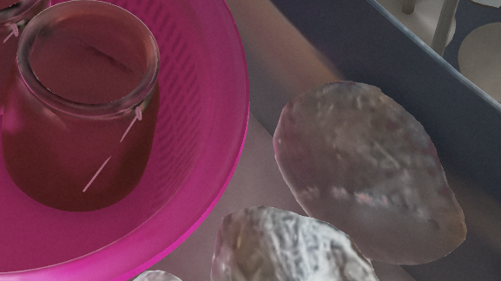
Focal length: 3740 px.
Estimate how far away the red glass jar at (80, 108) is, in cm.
210.9
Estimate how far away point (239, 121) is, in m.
2.033
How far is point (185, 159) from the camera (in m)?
2.064
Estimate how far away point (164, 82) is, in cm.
211.4
